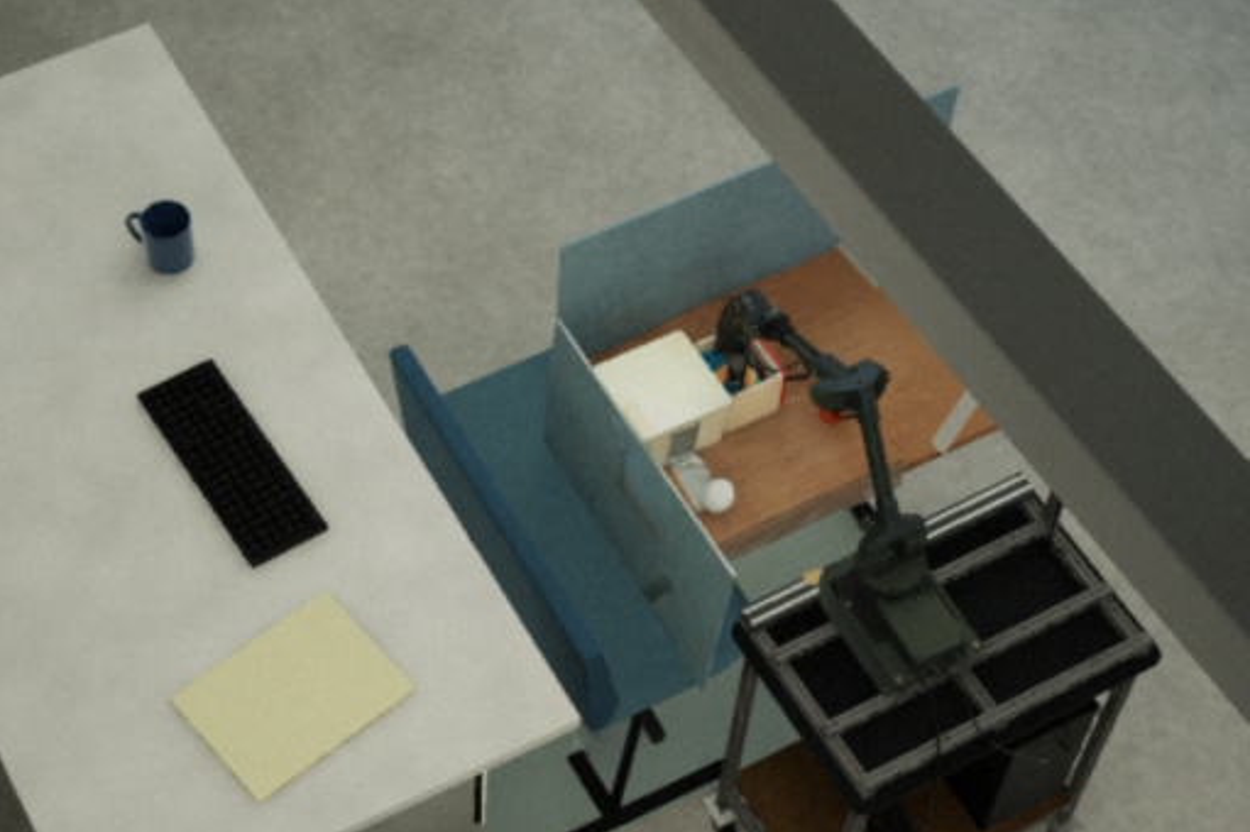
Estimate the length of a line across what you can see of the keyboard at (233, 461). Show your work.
True size ≈ 13.4 cm
Opposite edges: (196, 486), (268, 438)
Size in the image = √((268 − 196)² + (486 − 438)²) = 87 px
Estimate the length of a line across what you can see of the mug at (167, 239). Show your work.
True size ≈ 11.3 cm
Opposite edges: (151, 205), (183, 271)
Size in the image = √((183 − 151)² + (271 − 205)²) = 73 px
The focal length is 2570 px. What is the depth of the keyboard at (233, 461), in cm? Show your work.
Distance from the camera = focal length × true size / size in the image = 2570 × 13.4 / 87 = 395.8 cm
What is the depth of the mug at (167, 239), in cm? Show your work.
Distance from the camera = focal length × true size / size in the image = 2570 × 11.3 / 73 = 397.8 cm
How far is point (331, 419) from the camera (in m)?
3.90
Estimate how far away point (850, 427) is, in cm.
395.2
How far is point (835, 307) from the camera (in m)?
4.08
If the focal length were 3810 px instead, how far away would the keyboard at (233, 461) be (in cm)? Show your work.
Distance from the camera = focal length × true size / size in the image = 3810 × 13.4 / 87 = 586.8 cm
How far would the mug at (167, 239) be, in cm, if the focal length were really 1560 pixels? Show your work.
Distance from the camera = focal length × true size / size in the image = 1560 × 11.3 / 73 = 241.5 cm
